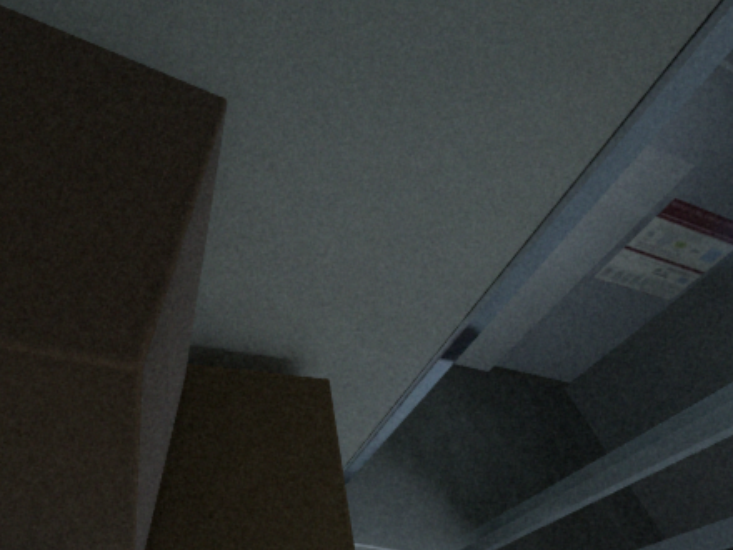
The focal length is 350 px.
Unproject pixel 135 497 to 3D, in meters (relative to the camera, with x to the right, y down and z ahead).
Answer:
(-0.127, 0.121, 0.164)

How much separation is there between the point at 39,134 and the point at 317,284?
423 mm

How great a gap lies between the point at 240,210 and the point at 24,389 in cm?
39.3

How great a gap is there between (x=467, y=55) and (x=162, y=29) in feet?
1.059

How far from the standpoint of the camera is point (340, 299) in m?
0.588

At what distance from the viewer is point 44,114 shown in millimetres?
169

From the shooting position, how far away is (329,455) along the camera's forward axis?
1.613ft

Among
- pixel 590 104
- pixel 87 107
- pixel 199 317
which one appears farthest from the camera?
pixel 199 317

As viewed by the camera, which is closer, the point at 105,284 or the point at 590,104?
the point at 105,284

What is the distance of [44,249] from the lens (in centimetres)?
11.7

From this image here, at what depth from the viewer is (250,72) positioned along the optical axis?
37.7cm

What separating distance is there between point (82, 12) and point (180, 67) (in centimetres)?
9.9

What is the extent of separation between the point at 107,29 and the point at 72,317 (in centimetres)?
38.7

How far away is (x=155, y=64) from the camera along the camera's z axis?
355 millimetres

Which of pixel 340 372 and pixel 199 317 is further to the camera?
pixel 340 372

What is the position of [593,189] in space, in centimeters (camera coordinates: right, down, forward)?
(30.0, -11.4, 54.4)

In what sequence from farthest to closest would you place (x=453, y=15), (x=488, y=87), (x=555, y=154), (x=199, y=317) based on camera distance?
1. (x=199, y=317)
2. (x=555, y=154)
3. (x=488, y=87)
4. (x=453, y=15)

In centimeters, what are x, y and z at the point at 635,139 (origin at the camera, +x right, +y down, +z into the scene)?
(32.6, -16.7, 50.9)

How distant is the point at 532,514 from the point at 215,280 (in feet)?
4.860

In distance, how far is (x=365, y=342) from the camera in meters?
0.659

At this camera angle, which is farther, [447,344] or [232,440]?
[447,344]

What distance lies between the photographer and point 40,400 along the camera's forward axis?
0.347ft

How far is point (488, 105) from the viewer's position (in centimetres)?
44.4
